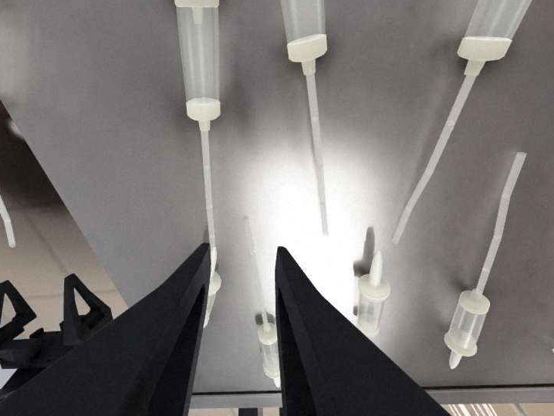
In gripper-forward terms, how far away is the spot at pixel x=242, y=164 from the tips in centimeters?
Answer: 4.5 cm.
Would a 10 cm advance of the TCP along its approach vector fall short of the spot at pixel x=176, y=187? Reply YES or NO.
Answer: NO.
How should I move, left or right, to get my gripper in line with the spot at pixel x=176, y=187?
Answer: Left.
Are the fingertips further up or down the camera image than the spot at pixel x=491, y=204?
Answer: Down.
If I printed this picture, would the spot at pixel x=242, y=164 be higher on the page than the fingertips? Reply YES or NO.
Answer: YES.
